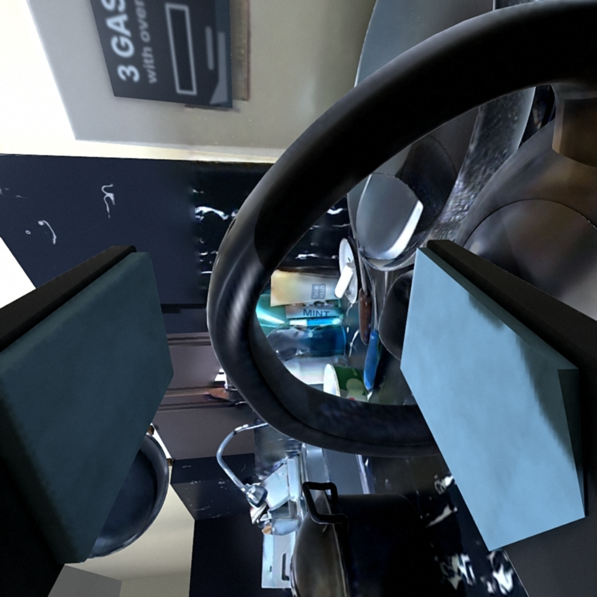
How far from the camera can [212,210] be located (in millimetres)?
593

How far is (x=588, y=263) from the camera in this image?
9.8 centimetres

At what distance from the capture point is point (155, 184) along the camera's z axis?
0.548 metres

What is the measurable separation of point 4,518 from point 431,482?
0.415m

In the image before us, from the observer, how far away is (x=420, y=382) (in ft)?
0.217

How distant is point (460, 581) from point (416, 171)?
1.404ft

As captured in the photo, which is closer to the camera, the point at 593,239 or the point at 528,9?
the point at 528,9

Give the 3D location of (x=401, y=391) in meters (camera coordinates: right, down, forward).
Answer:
(0.130, 0.117, 0.437)

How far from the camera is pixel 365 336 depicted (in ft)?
1.640

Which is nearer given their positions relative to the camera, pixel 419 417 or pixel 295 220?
pixel 295 220

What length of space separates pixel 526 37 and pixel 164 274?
0.693 metres

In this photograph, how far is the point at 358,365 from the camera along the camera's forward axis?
24.20 inches

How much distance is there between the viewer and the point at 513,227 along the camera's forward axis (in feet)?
0.409

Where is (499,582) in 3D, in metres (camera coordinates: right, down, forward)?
(0.155, 0.220, 0.269)

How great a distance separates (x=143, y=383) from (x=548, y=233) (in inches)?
4.84

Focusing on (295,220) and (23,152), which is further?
(23,152)

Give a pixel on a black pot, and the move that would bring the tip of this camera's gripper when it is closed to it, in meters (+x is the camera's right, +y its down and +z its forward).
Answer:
(371, 531), offset (0.080, 0.242, 0.294)

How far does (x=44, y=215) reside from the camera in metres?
0.565
